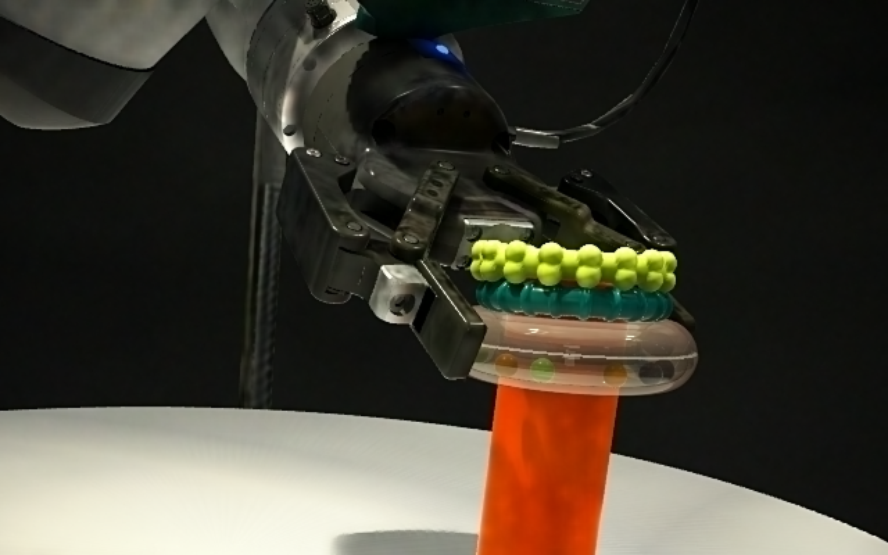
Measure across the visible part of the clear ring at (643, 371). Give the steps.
Actual size: about 6.9 cm
Opposite edges: (481, 346), (697, 362)
Size in the image = sqrt((697 - 481)^2 + (362 - 346)^2) = 217 px
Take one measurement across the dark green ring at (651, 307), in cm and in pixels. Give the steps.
Actual size: about 6.4 cm
Opposite edges: (475, 294), (672, 308)
Size in the image = sqrt((672 - 475)^2 + (308 - 294)^2) = 197 px
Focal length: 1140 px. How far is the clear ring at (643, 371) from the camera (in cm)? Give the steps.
Depth = focal length * actual size / size in the image = 1140 * 6.9 / 217 = 36.2 cm
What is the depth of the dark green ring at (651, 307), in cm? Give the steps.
Depth = focal length * actual size / size in the image = 1140 * 6.4 / 197 = 37.0 cm
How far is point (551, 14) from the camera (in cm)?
48.9
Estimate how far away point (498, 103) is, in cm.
155.4
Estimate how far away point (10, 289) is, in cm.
152.0
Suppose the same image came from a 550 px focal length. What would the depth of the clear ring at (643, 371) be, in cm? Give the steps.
Depth = focal length * actual size / size in the image = 550 * 6.9 / 217 = 17.5 cm
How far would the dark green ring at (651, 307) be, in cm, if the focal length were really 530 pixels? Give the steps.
Depth = focal length * actual size / size in the image = 530 * 6.4 / 197 = 17.2 cm
